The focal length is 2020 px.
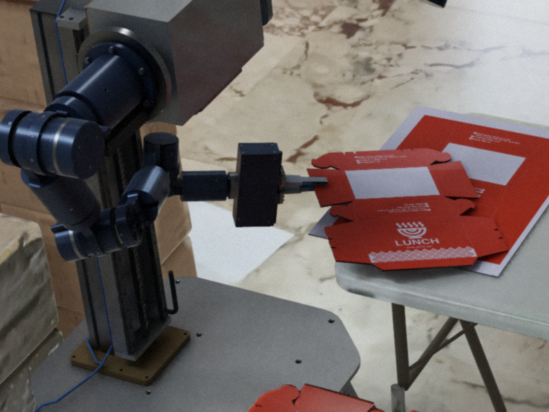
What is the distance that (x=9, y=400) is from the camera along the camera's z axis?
13.947 ft

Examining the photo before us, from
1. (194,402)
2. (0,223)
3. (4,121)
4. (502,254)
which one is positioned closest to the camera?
(4,121)

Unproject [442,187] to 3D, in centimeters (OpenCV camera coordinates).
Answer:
(31.8, -3.6, 382.6)

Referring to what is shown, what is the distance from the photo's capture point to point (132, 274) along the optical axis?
392.0 cm

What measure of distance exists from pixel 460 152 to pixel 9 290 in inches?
38.32

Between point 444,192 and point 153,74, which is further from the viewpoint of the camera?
point 444,192

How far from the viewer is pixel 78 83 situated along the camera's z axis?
129.39 inches

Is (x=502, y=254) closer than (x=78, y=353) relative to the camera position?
Yes

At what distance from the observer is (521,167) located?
12.720 ft

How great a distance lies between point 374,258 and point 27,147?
72.7cm

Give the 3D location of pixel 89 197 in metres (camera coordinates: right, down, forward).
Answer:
(-0.310, -0.014, 3.400)

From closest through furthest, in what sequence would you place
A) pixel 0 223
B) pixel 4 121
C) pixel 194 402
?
pixel 4 121 → pixel 194 402 → pixel 0 223

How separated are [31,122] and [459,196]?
948 mm

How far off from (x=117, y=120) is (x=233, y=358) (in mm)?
840

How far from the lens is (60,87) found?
3.685 m

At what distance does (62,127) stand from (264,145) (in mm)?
659

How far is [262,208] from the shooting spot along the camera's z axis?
12.462ft

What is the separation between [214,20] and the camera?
3461 millimetres

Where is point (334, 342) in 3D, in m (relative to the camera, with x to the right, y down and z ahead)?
(0.120, 0.270, 4.018)

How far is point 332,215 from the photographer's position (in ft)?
12.222

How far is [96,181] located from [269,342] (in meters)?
0.544

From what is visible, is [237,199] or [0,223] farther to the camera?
[0,223]

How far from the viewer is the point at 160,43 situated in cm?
335.7
